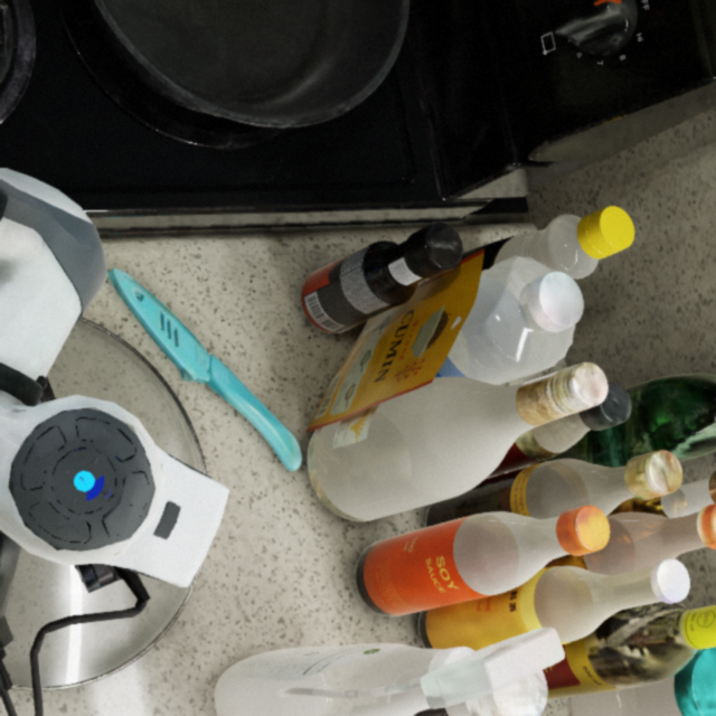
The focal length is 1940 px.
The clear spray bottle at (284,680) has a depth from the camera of one hundred thirty centimetres.
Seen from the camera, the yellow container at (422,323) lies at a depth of one hundred forty-two centimetres.
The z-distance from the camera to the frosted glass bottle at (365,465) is one hundred thirty-nine centimetres.
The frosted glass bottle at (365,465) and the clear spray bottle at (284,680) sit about eighteen centimetres from each other.
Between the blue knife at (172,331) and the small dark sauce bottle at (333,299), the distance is thirteen centimetres.
